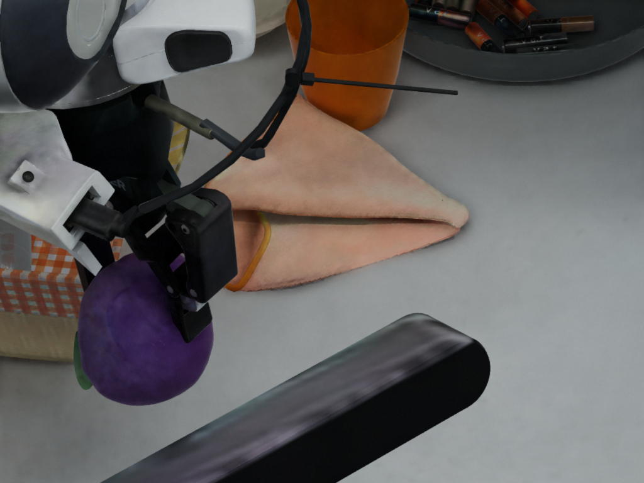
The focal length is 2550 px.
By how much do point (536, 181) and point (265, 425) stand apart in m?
0.755

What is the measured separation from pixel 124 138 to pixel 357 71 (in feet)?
1.270

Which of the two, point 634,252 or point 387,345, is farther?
point 634,252

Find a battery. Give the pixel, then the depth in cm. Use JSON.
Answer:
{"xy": [430, 15], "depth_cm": 173.6}

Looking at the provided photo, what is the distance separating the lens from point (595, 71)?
5.609 feet

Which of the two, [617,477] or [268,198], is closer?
[617,477]

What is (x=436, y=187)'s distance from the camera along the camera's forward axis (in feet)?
5.377

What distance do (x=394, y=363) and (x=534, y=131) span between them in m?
0.764

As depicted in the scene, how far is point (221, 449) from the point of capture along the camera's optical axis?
90.1 centimetres

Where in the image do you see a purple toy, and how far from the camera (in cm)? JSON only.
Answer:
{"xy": [138, 334], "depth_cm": 134.6}

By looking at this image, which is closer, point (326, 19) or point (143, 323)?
point (143, 323)

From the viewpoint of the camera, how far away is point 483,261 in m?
1.593

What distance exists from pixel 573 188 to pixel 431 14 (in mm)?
180

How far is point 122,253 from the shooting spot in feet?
5.276

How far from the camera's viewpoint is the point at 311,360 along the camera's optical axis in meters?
1.541

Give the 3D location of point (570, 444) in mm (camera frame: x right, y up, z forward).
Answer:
(145, -119, 1490)

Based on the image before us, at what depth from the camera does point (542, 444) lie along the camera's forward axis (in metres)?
1.490

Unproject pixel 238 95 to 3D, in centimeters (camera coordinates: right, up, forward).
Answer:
(-5.6, 9.7, 170.5)

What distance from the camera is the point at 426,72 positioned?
1.714m
